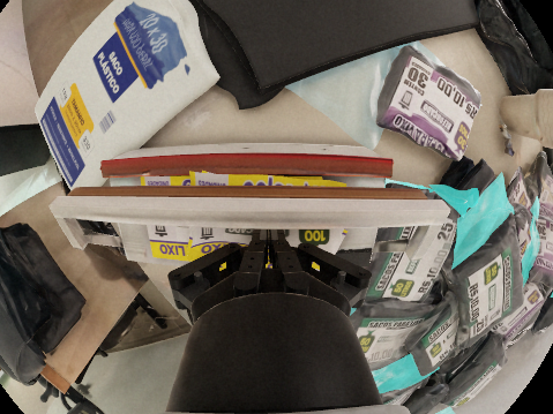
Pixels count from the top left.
In gripper coordinates, the offset from the fingertips to the spot at column 398, row 89 is 151 millimetres right, 153 millimetres up and 45 millimetres forward.
With respect to the gripper tips, the lateral displacement of the spot at column 50, row 98 is 357 millimetres left.
The left/right gap between the gripper fingers and the spot at column 344, row 174 measures 70 millimetres right.
Along where the gripper points, the separation between its tips and the spot at column 344, row 174 is 10 millimetres.
To face the spot at column 344, row 174 head-on, the arm should shift in its camera frame up.
Moving straight along its axis, the tool tip reaches the level of the spot at column 50, row 98 after 72 millimetres.
Looking through the wrist camera, the vertical separation between the gripper's forward line and the spot at column 50, row 98 is 186 millimetres up.
